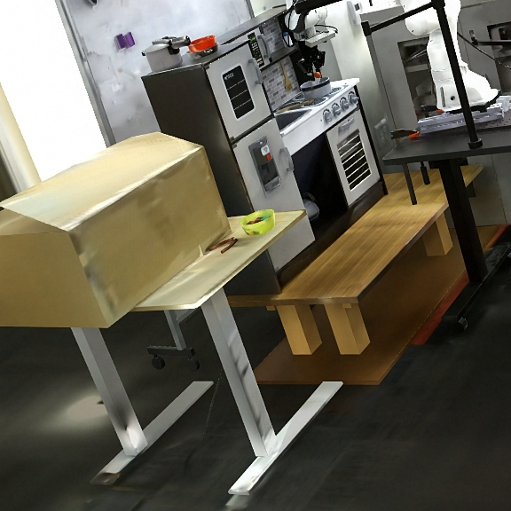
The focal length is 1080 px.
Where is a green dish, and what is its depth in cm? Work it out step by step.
Location: (261, 226)
Edge pixels: (241, 227), (274, 218)
Apparent size = √((274 − 241)² + (227 − 218)²) = 34 px
Physical size ≈ 11.2 cm
Depth = focal length × physical size / apparent size = 1080 × 11.2 / 34 = 355.8 cm
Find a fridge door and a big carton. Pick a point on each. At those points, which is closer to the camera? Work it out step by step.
Fridge door: at (245, 106), depth ≈ 388.8 cm
Big carton: at (95, 276), depth ≈ 317.2 cm
Comparison: 317.2 < 388.8
Answer: big carton
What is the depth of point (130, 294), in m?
3.283
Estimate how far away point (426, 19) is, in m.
3.706
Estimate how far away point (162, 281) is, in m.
3.396
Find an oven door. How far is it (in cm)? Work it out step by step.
Location: (344, 146)
Edge pixels: (342, 120), (364, 191)
Apparent size = √((364 − 342)² + (191 − 120)²) = 74 px
Physical size ≈ 31.8 cm
Depth = focal length × physical size / apparent size = 1080 × 31.8 / 74 = 464.1 cm
